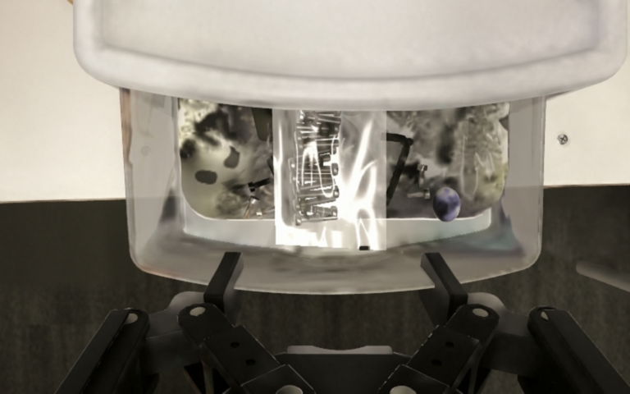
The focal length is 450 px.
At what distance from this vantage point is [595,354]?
0.122 m

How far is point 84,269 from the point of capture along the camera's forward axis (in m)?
1.136

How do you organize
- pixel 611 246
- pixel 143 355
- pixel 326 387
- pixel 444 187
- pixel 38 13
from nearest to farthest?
pixel 326 387 < pixel 143 355 < pixel 444 187 < pixel 38 13 < pixel 611 246

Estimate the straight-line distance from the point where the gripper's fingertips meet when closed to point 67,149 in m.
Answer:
0.228

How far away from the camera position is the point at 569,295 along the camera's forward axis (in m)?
1.129

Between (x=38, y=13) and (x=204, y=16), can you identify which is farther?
(x=38, y=13)

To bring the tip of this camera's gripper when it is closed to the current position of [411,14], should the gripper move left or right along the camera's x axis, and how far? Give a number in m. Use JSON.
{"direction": "right", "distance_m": 0.024}

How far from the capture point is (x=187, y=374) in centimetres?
14.8

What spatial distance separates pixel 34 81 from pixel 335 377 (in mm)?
316

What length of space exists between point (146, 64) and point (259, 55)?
1.40 inches

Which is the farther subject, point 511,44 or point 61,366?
point 61,366

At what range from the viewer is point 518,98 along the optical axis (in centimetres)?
15.1

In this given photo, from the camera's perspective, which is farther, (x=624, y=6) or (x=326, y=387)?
(x=624, y=6)

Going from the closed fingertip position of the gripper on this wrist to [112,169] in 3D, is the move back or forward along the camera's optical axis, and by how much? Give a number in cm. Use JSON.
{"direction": "forward", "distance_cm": 12.0}

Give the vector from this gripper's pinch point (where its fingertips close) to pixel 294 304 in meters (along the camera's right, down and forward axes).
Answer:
(-0.058, 0.242, 0.933)

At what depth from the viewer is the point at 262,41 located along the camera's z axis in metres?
0.146

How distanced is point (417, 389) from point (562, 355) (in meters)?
0.049

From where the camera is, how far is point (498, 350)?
0.143 metres

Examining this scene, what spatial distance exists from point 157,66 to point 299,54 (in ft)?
0.147

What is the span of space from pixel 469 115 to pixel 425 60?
0.175 ft

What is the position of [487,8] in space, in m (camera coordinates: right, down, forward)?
(0.057, -0.062, 0.147)

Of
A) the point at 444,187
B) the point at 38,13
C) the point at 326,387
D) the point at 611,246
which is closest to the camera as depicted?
the point at 326,387

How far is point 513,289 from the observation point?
3.705 feet

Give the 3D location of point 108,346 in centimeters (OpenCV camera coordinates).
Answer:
(-5.8, 4.2, 12.5)

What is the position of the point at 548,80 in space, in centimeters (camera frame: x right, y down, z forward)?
(7.4, -3.7, 14.3)

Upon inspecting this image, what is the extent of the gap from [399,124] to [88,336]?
119.3 cm

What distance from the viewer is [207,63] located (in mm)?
145
